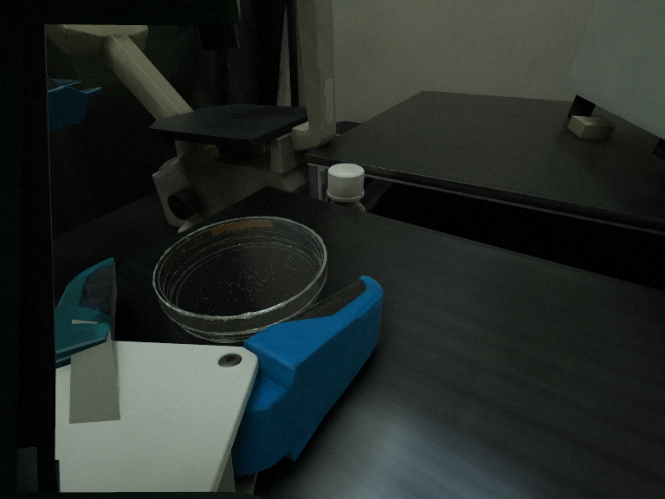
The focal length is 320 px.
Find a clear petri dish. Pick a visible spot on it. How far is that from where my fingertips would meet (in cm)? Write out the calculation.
Where the fingertips would meet: at (246, 279), depth ≈ 19.6 cm
Clear petri dish: at (253, 277), depth ≈ 17.7 cm
Forward = object depth − fingertip depth = 17.7 − 19.6 = -1.9 cm
Right of the fingertips ≈ 0.9 cm
Down from the fingertips ≈ -0.3 cm
Straight-line distance = √(forward² + right² + down²) = √((-1.9)² + 0.9² + (-0.3)²) = 2.1 cm
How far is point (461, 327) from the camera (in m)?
0.18
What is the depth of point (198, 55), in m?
1.16
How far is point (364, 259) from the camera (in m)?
0.23
